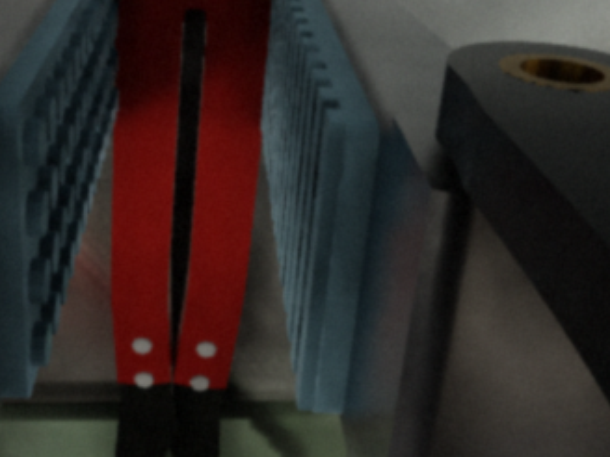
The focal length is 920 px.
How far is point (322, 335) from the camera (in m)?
0.06
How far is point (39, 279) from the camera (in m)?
0.06
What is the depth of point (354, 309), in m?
0.06
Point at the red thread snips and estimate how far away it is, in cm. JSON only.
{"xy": [172, 407], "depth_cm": 14.4}
